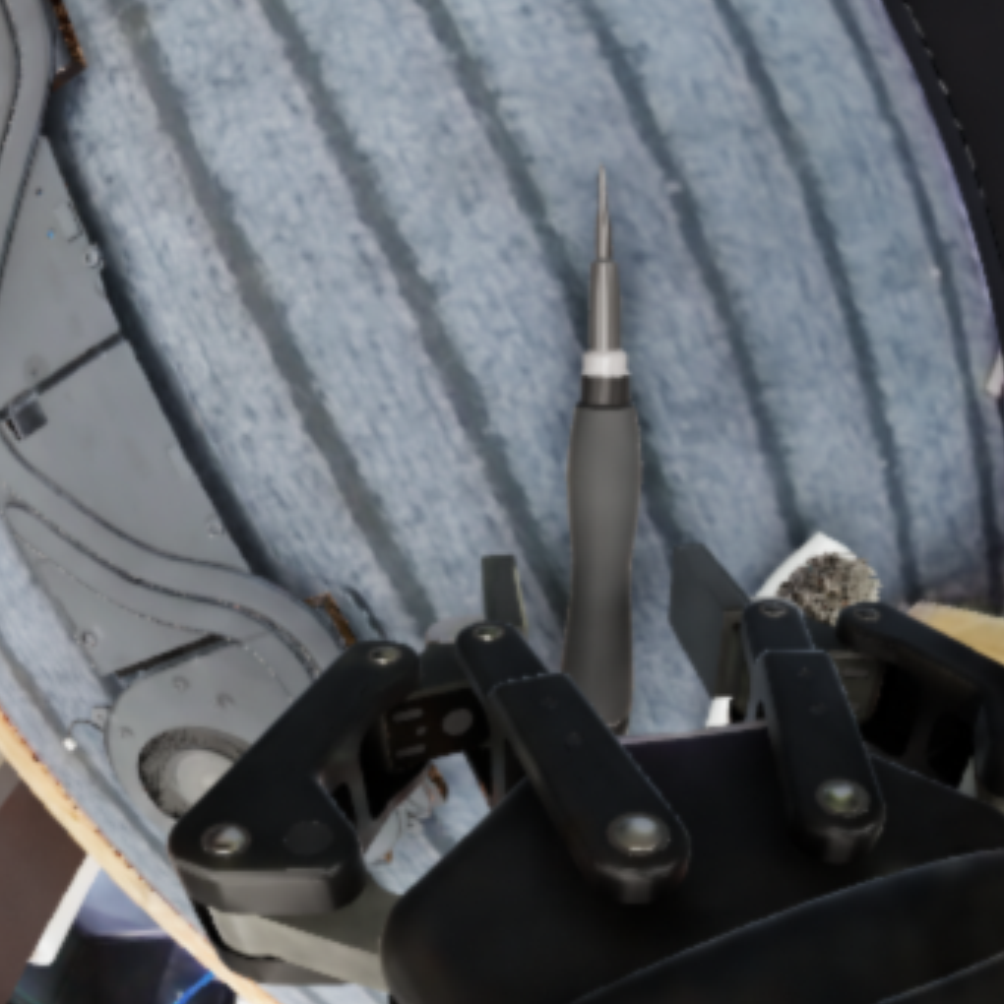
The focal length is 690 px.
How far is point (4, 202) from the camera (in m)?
0.143
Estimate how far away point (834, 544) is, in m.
0.174
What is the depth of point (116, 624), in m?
0.178
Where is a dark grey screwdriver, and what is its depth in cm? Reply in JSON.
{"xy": [600, 630], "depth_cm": 16.9}
